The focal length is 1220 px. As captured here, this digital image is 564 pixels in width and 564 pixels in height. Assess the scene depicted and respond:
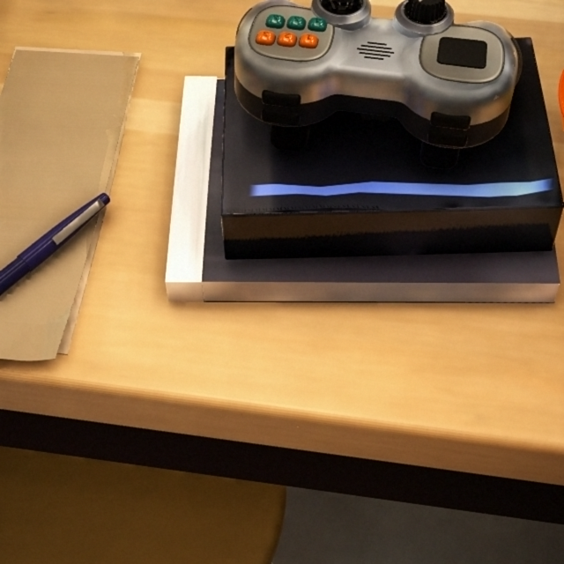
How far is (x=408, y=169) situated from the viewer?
63.2 cm

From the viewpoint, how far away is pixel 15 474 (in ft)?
3.199

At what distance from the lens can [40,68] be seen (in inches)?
29.78

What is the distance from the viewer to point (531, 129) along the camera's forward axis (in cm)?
64.6

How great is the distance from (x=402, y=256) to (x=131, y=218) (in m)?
0.157

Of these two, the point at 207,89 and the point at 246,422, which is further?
the point at 207,89

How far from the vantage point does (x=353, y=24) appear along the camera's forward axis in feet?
2.018

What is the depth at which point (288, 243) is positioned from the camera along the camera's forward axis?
636 mm

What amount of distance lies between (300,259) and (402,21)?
5.26 inches

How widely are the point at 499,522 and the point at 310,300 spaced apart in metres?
1.050

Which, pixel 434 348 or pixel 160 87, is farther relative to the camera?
pixel 160 87

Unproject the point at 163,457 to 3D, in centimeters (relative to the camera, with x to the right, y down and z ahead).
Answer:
(-6.9, 10.2, 70.9)

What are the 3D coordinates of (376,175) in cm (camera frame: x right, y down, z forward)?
(4.9, -5.5, 62.9)

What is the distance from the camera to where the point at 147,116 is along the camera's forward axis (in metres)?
0.736

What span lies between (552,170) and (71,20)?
1.103 ft

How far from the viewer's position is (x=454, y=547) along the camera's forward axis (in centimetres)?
159.9

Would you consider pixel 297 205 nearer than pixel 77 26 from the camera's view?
Yes

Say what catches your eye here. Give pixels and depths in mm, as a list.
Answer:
- dark blue pen (11, 279): 652 mm
- book (367, 277): 639 mm
- silver game controller (286, 74): 591 mm
